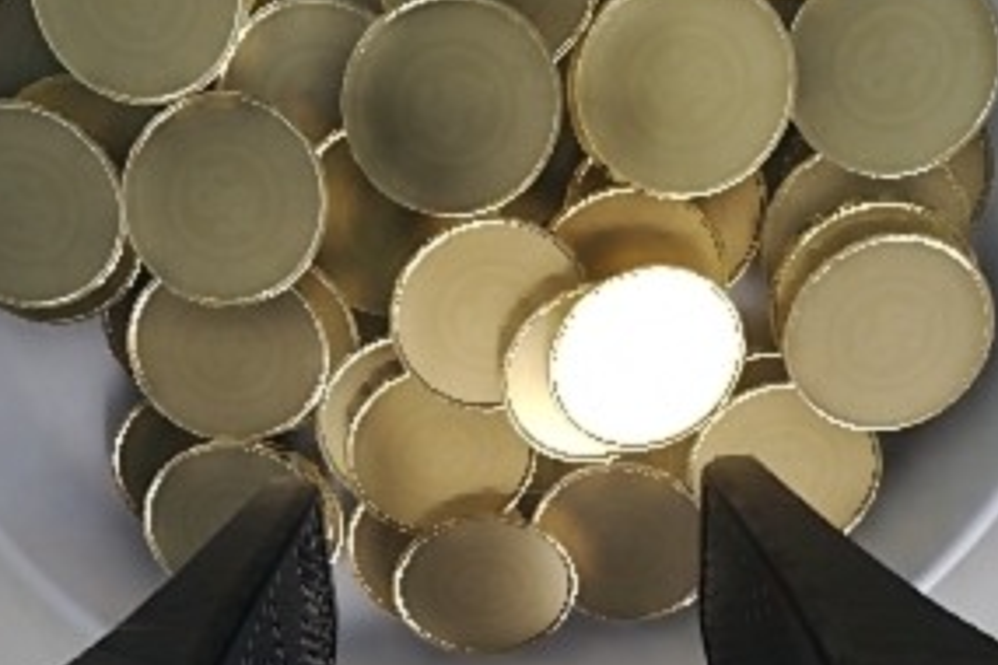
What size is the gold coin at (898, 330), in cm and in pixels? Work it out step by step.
True size ≈ 3.4 cm
Edges: (785, 330), (994, 330)
Size in pixels = 994 − 785 = 209 px
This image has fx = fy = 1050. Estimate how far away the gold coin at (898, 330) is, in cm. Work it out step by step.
Distance from the camera = focal length × true size ÷ size in pixels = 1050 × 3.4 ÷ 209 = 17.1 cm
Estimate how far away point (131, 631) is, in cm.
8.8
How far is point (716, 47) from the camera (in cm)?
16.0
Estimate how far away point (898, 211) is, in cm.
16.6
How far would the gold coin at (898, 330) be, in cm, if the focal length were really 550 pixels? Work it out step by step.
Distance from the camera = focal length × true size ÷ size in pixels = 550 × 3.4 ÷ 209 = 8.9 cm
